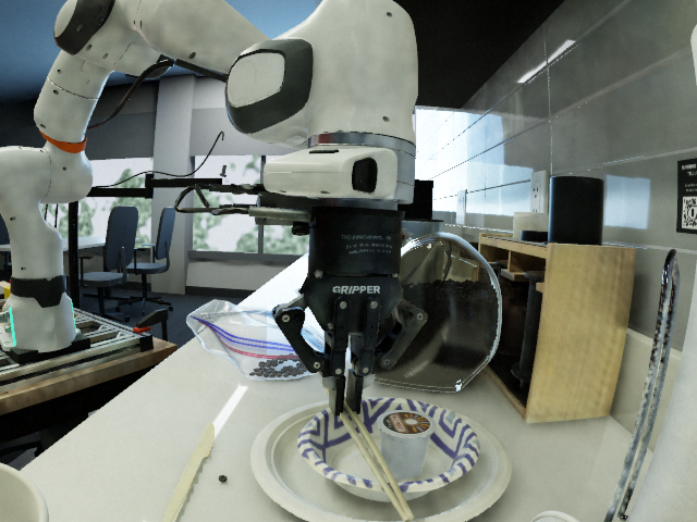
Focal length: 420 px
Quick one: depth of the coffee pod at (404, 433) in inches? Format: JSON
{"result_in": 12.2}
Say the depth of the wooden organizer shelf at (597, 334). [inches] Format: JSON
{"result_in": 15.9}
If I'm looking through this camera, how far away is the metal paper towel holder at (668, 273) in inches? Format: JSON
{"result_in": 6.7}
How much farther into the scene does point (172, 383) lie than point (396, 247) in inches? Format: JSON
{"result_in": 6.4}
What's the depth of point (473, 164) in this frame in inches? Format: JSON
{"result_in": 46.9}
